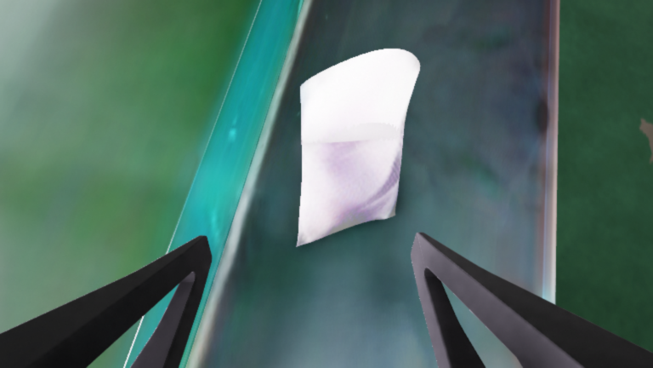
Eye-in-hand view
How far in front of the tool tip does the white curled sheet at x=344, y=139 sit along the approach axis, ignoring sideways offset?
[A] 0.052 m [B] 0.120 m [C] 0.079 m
[B] 0.120 m
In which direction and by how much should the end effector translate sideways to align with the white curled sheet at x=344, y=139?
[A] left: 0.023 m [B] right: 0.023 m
[B] right: 0.023 m
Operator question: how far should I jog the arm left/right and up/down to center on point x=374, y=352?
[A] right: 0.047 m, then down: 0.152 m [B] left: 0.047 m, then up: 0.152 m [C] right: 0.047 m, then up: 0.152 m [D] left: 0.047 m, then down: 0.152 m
[A] right: 0.047 m, then down: 0.152 m
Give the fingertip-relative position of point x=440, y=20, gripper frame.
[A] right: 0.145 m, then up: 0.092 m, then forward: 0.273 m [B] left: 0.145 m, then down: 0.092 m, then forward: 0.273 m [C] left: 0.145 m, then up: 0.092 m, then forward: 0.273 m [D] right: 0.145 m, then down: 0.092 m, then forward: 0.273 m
[A] right: 0.145 m, then up: 0.092 m, then forward: 0.273 m
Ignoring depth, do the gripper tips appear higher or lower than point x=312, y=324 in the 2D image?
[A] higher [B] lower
[A] higher
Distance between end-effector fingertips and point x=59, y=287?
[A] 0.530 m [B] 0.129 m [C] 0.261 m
[C] 0.261 m
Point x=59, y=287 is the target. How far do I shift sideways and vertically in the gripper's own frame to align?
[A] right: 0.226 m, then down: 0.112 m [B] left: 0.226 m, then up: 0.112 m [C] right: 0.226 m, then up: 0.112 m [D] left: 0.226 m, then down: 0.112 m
[D] left: 0.226 m, then down: 0.112 m
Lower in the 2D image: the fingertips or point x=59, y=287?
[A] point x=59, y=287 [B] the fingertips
[A] point x=59, y=287
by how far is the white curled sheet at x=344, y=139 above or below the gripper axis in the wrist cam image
Up: 0.003 m
